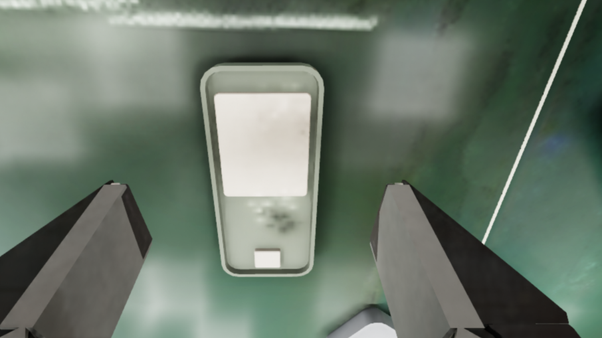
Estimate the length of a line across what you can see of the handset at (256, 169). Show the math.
Real size ~ 5.0 cm
Opposite edges: (209, 169), (318, 169)
Size in pixels = 318 - 209 = 109 px
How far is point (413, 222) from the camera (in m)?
0.067
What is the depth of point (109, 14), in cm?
11.3
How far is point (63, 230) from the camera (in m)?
0.066
